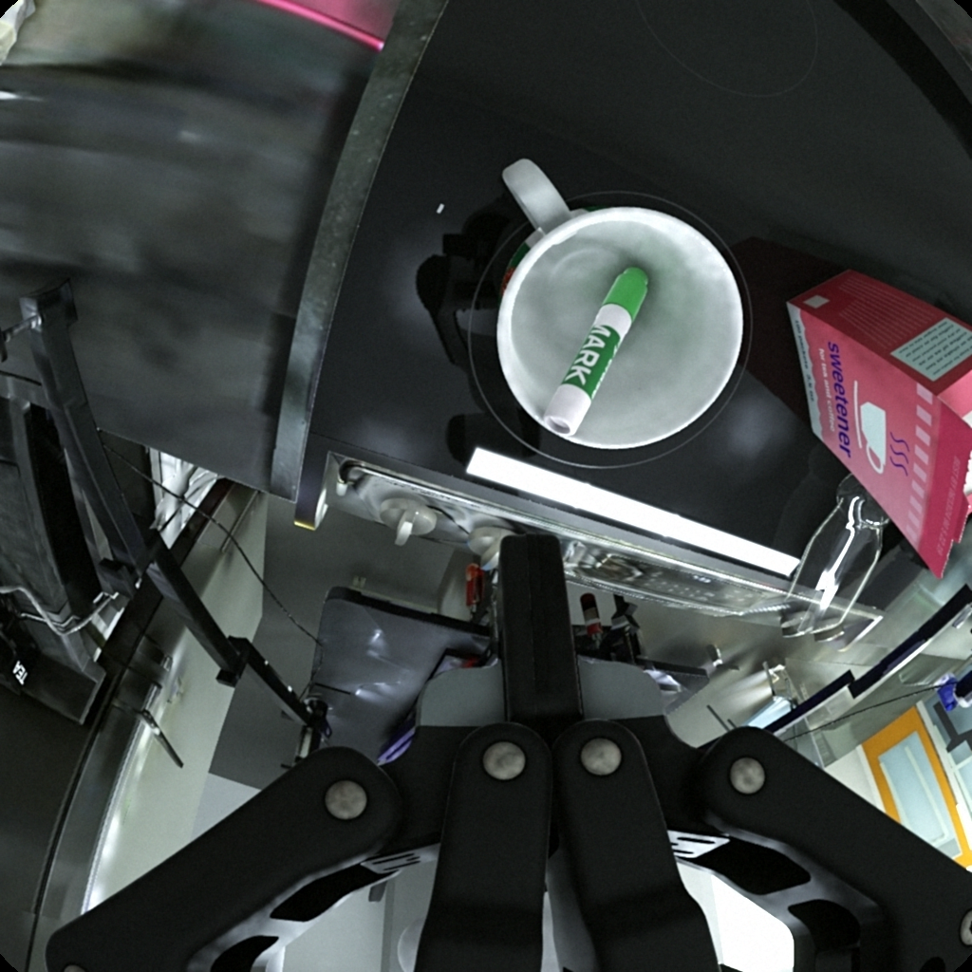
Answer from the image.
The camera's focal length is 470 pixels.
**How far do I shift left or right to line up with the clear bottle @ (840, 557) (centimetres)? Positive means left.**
-33

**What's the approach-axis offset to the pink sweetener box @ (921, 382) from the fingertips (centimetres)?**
9

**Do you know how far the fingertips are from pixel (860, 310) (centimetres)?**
29

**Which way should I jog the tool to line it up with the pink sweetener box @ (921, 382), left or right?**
right

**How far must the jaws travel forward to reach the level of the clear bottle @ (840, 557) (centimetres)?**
18

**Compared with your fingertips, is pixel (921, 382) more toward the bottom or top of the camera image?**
top

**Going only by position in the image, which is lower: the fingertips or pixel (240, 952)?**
pixel (240, 952)

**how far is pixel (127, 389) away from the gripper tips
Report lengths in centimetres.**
40

